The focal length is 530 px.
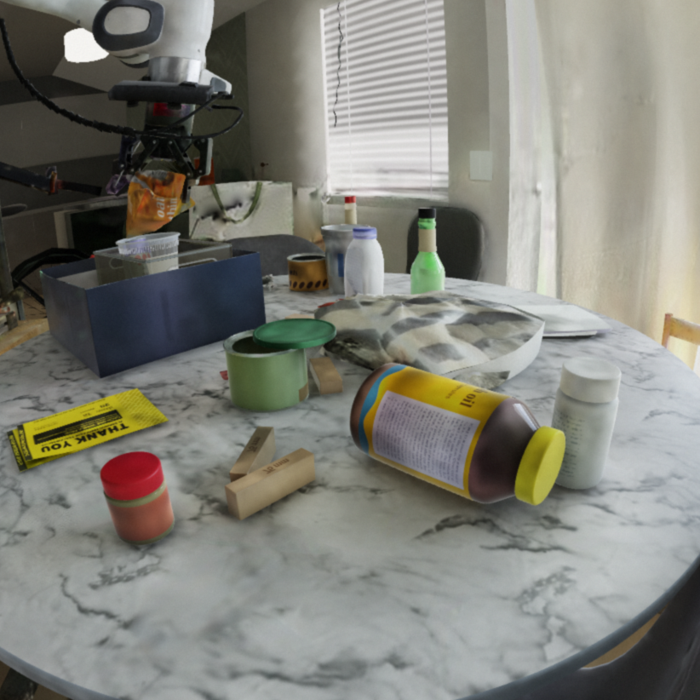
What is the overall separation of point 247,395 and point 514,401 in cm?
27.5

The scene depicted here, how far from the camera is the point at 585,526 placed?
33.8 centimetres

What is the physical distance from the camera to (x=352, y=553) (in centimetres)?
32.7

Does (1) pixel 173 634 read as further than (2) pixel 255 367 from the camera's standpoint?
No

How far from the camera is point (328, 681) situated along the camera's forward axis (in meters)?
0.231

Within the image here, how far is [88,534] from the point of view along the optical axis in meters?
0.339

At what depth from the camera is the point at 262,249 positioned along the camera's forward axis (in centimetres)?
143.8

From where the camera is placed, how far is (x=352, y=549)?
33.1 centimetres

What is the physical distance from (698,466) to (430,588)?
28.9 cm

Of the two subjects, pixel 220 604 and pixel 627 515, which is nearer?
pixel 220 604

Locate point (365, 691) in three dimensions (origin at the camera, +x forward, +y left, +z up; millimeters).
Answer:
(225, -9, -169)

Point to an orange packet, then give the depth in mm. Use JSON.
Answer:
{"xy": [158, 192], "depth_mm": 736}

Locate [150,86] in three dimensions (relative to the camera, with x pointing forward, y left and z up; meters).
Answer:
(0.614, 0.263, 0.357)

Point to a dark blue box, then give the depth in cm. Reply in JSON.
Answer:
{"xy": [170, 305], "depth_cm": 67.9}

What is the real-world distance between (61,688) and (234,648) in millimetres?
105

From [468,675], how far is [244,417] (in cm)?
34.7

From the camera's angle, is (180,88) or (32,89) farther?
(180,88)

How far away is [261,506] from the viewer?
0.373 meters

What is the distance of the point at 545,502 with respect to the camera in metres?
0.369
